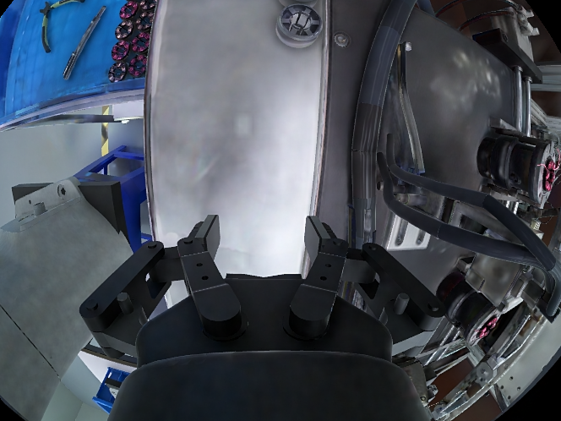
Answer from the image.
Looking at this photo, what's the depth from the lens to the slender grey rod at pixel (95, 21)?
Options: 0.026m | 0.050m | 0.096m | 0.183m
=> 0.183m
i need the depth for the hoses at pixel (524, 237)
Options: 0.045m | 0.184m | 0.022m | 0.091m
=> 0.045m
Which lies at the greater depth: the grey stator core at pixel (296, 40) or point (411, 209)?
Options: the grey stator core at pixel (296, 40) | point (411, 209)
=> the grey stator core at pixel (296, 40)
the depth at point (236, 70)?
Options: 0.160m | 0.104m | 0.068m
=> 0.160m
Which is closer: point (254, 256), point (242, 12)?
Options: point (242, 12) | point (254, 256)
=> point (242, 12)
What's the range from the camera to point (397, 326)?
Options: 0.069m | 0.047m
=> 0.069m
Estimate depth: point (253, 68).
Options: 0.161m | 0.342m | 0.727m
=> 0.161m
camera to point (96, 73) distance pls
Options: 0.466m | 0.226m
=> 0.226m
